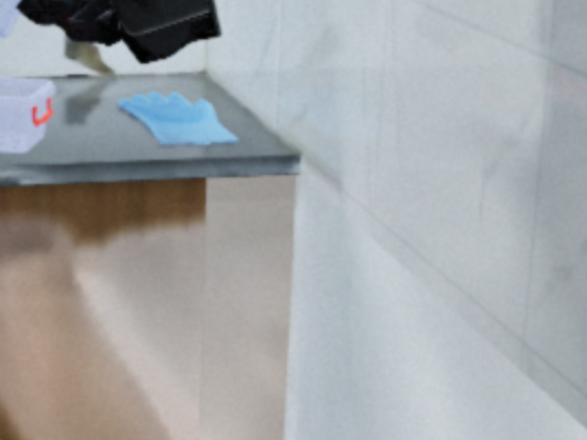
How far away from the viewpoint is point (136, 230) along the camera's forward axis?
7.633ft

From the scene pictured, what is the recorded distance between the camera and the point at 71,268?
91.05 inches

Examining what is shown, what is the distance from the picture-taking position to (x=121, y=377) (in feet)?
7.85

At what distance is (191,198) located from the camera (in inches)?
92.03

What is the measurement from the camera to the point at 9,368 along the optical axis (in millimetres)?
2331

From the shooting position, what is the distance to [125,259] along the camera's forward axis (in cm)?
233.5

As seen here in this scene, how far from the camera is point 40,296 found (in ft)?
7.58

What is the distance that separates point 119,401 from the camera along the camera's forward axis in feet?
7.88

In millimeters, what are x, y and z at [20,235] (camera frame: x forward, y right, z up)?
(2273, -407, -23)

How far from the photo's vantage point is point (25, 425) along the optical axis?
236.7cm
